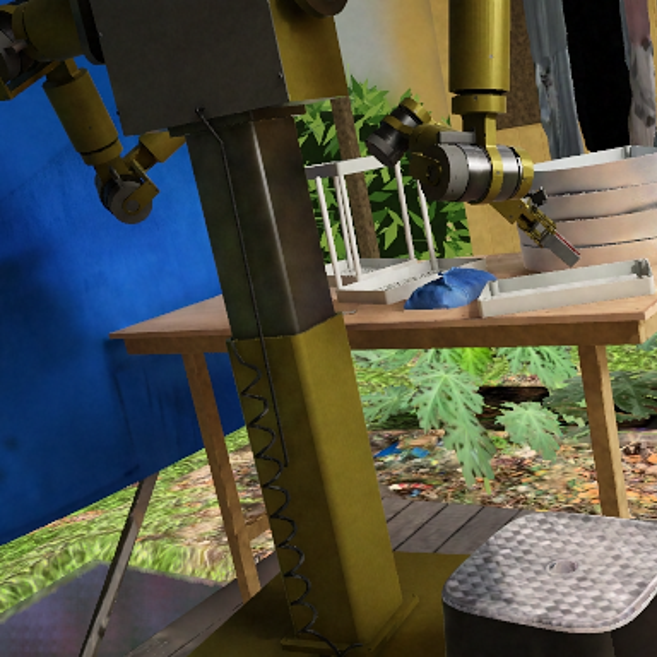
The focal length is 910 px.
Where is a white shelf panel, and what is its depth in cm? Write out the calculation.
Position in the image: (587, 296)
Edges: (477, 300), (653, 275)
Apparent size = √((653 − 477)² + (300 − 275)²) = 178 px
True size ≈ 27.9 cm
Distance = focal length × true size / apparent size = 910 × 27.9 / 178 = 142.6 cm
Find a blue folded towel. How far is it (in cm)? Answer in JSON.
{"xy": [443, 296], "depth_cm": 160.1}
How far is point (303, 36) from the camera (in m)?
1.257
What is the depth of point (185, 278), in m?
2.207
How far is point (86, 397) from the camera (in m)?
1.972
